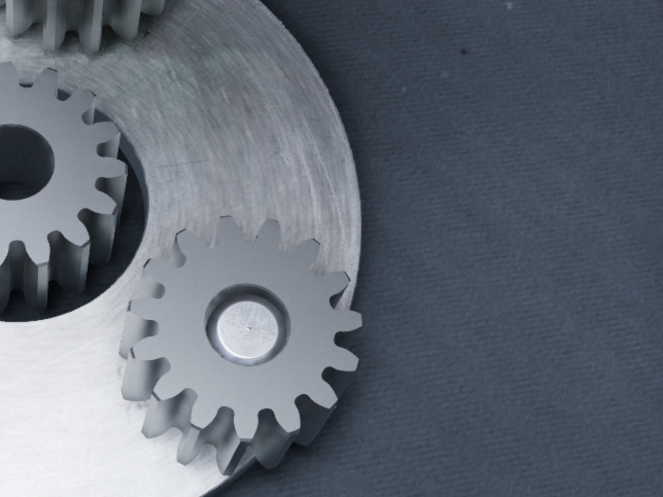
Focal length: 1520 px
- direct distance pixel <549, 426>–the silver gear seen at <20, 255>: 11.1 cm
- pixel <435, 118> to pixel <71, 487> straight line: 11.4 cm
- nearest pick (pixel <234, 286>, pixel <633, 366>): pixel <234, 286>
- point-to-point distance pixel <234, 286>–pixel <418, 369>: 5.4 cm
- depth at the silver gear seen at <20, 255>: 28.2 cm
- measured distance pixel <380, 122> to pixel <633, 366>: 7.4 cm
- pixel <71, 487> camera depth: 27.8 cm
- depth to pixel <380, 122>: 32.8 cm
